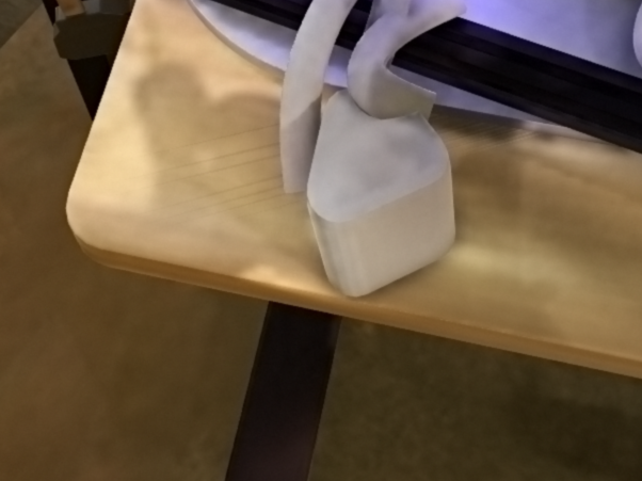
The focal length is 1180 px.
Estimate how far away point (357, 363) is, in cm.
140.9
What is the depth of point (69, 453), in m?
1.371
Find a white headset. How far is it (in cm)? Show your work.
Pixel: (362, 192)
Opposite edges: (280, 113), (427, 121)
Apparent size = √((427 − 280)² + (121 − 113)²) = 147 px
Physical size ≈ 6.9 cm
Distance from the camera = focal length × physical size / apparent size = 1180 × 6.9 / 147 = 55.4 cm
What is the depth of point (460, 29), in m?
0.600
